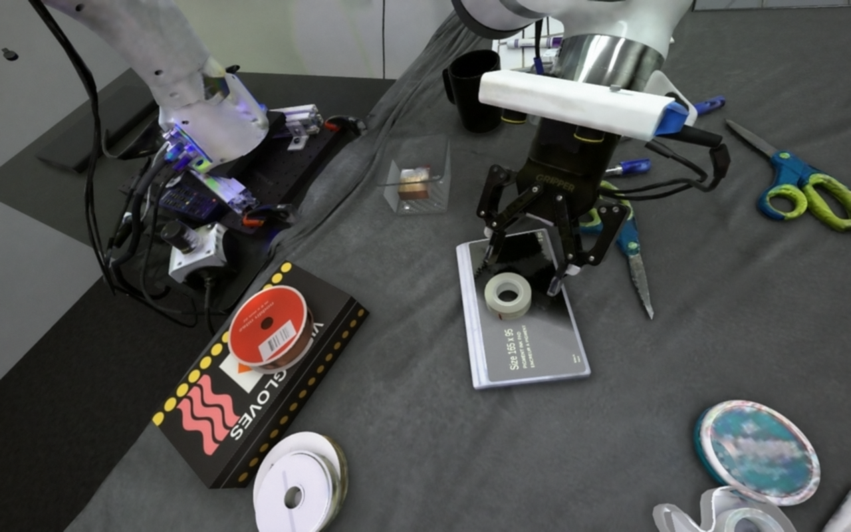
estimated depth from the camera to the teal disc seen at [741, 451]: 11.8 inches
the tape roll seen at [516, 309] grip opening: 2.0 inches
